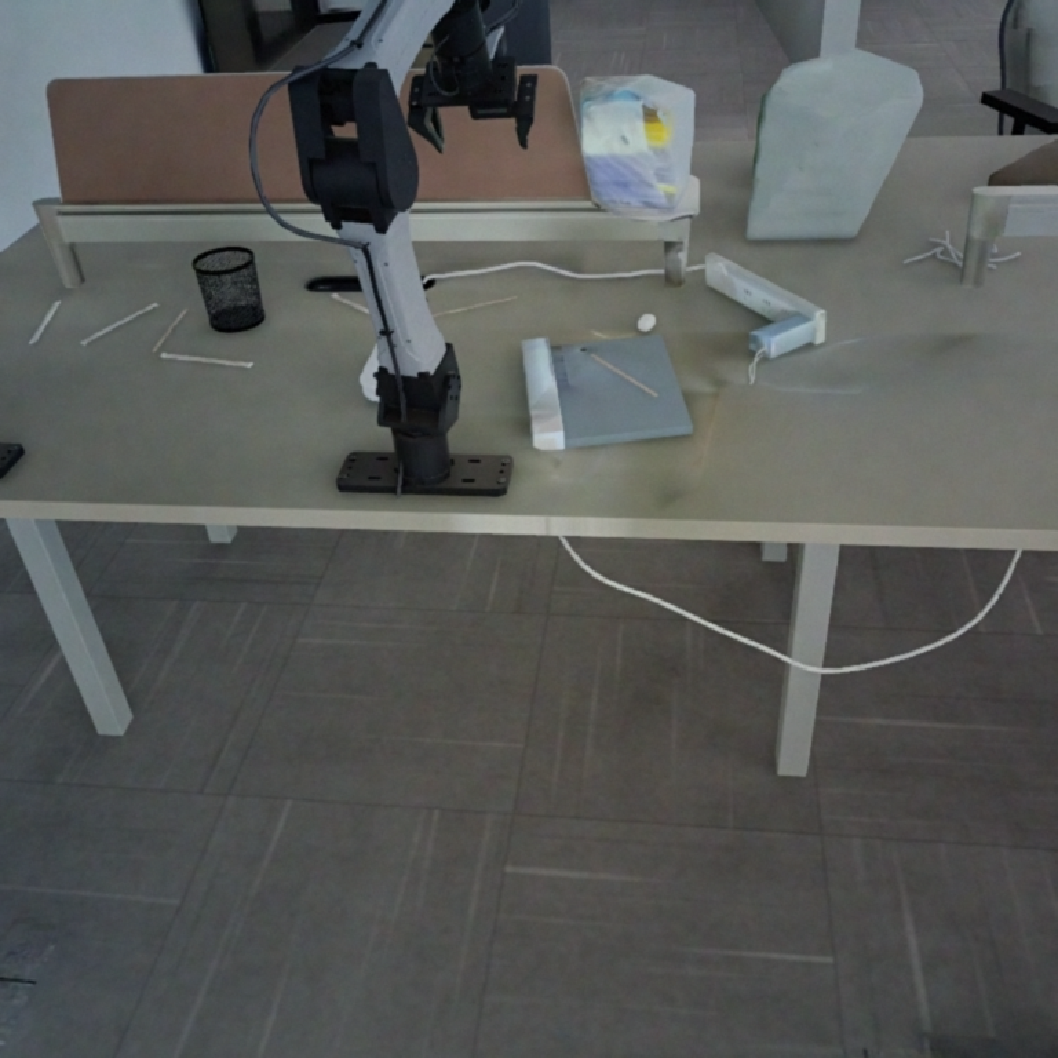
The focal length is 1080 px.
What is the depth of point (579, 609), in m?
2.208
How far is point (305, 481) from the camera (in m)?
1.274
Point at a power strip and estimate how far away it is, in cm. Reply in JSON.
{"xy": [794, 323], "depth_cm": 144.7}
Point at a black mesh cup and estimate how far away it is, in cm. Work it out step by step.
Location: (237, 316)
Edge pixels: (221, 248), (236, 331)
Apparent size = √((236 - 221)² + (331 - 248)²) = 84 px
Physical size ≈ 12.9 cm
Depth = focal length × physical size / apparent size = 1080 × 12.9 / 84 = 165.9 cm
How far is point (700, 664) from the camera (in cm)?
206.2
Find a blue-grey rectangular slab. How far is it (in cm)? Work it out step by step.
Location: (572, 419)
Edge pixels: (527, 396), (676, 378)
Apparent size = √((676 - 527)² + (396 - 378)²) = 150 px
Physical size ≈ 19.5 cm
Depth = focal length × physical size / apparent size = 1080 × 19.5 / 150 = 140.4 cm
